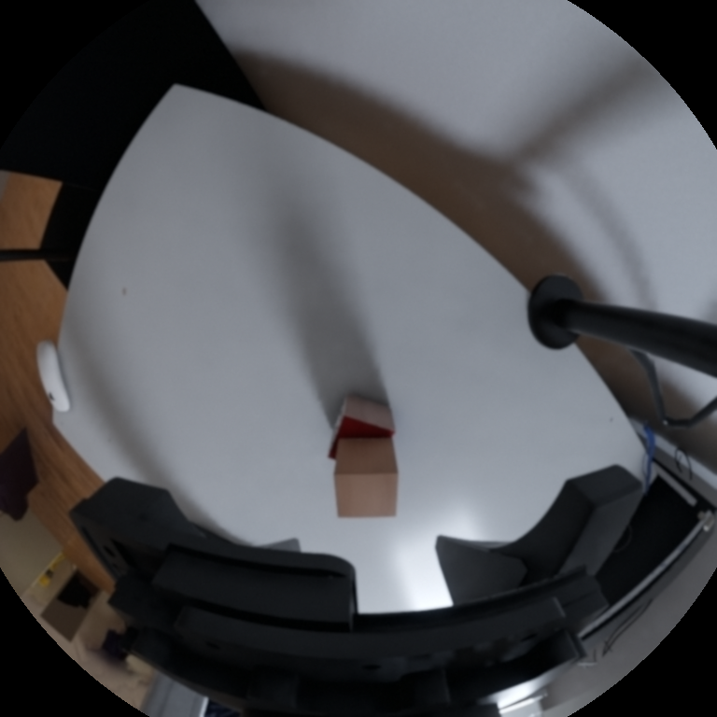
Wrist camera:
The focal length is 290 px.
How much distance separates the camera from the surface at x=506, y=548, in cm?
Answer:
6.4 centimetres
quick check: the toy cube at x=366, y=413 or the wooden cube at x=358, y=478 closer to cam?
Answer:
the wooden cube
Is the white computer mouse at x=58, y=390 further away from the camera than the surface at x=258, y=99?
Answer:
no
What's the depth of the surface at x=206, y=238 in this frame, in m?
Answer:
0.208 metres
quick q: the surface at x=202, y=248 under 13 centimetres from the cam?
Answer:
no
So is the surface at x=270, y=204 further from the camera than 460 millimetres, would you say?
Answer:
no
